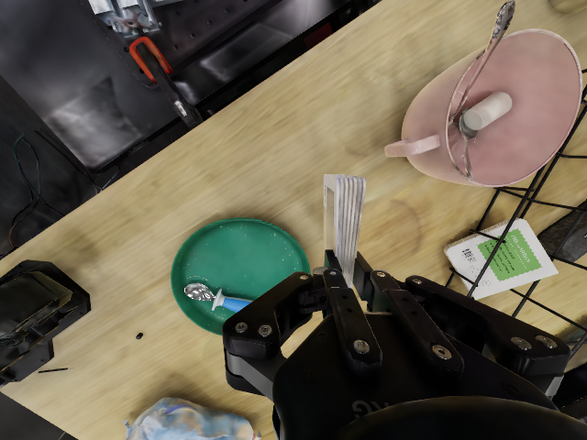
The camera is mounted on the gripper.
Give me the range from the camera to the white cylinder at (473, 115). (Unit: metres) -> It's roughly 0.229 m from the lens.
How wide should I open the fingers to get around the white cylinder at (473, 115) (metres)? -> I'd say 0.025 m.
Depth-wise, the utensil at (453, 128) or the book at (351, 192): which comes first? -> The book is nearer.
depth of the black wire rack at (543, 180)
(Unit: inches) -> Maybe 11.5 in.
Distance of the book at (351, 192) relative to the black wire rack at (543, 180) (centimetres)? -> I'd say 35.9 cm.
